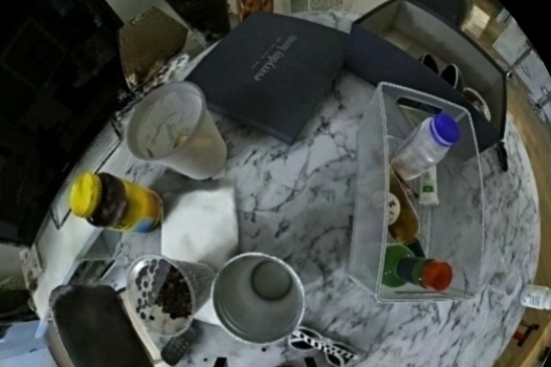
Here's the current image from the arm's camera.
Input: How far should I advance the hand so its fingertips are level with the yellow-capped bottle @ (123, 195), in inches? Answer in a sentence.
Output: Along the gripper's pointing direction, the yellow-capped bottle @ (123, 195) lies ahead of the fingertips by 4 in.
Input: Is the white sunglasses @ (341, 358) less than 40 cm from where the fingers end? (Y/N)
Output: Y
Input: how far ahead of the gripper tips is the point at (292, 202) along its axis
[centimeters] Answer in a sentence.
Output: The gripper's remaining advance to be level with the point at (292, 202) is 18 cm.
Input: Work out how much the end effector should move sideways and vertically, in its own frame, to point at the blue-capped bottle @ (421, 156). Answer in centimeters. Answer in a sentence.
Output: In gripper coordinates, pointing the fingers straight at the blue-capped bottle @ (421, 156) calls for a shift of 19 cm to the right and 19 cm up.
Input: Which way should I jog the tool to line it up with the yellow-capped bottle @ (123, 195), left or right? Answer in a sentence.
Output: To reach the yellow-capped bottle @ (123, 195), the hand has to go left.
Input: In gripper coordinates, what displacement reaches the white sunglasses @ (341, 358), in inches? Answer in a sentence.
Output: Measured from the fingertips in the tool frame, the white sunglasses @ (341, 358) lies 5 in to the right, 4 in down and 5 in forward.
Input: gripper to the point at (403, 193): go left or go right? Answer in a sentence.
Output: Relative to my fingers, the point at (403, 193) is on my right.
